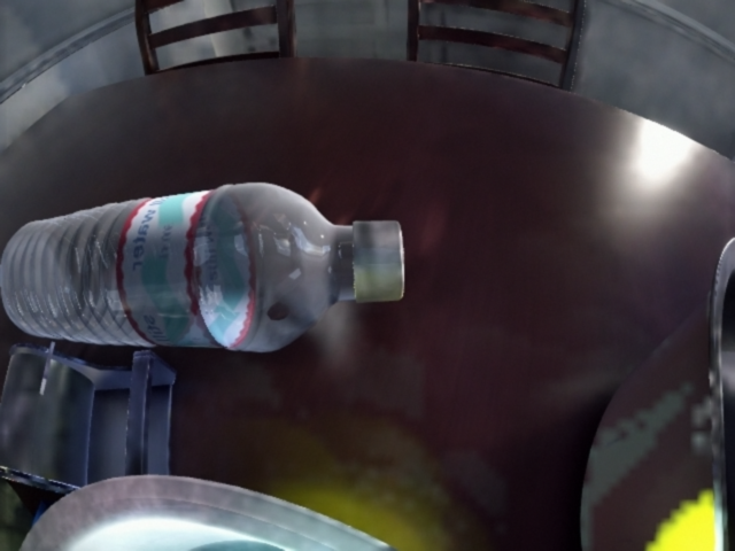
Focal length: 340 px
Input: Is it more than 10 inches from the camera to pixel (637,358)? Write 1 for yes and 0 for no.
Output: 0
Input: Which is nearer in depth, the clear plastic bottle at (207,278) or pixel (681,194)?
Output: The clear plastic bottle at (207,278) is closer.
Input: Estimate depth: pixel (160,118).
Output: About 11.9 inches from the camera.
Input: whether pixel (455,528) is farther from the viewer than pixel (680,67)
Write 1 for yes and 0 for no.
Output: 0
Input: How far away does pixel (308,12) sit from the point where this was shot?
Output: 31.1 inches or so.
